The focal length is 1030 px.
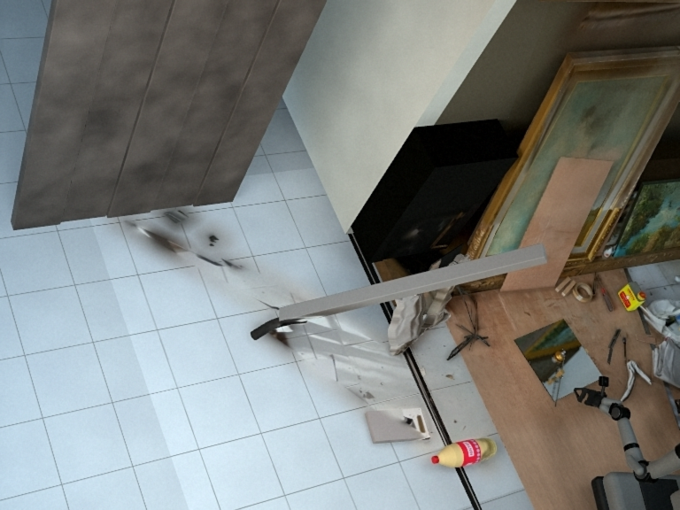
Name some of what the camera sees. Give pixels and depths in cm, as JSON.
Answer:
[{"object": "flat grey box", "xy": [413, 424], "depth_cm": 438.7}, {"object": "leaning plywood panel", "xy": [576, 197], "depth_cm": 481.1}, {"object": "mirror", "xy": [580, 363], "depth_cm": 494.1}]

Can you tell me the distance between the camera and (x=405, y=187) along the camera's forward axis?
4.369 m

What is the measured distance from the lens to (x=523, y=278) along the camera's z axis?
197.66 inches

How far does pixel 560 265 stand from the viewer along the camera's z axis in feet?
16.655

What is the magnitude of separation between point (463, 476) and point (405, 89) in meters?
1.650

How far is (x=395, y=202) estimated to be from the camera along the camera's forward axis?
4.457 m

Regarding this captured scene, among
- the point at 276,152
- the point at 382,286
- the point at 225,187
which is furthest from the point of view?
the point at 276,152

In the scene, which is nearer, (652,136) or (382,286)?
(382,286)

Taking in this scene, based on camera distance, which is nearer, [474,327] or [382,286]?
[382,286]

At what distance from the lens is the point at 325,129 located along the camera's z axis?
4.888m

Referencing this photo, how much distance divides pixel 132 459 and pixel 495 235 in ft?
6.403

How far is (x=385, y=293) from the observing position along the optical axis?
425.7 centimetres

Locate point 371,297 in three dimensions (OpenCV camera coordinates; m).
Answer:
(0.131, 0.178, 4.274)

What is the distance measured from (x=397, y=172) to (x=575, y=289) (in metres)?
1.319

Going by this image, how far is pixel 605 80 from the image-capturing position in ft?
14.267

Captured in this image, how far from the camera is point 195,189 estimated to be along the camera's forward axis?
14.888 ft

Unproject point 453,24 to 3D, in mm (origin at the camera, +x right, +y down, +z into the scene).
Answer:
(434, -880, 3926)

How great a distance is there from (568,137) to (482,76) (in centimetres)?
62.7
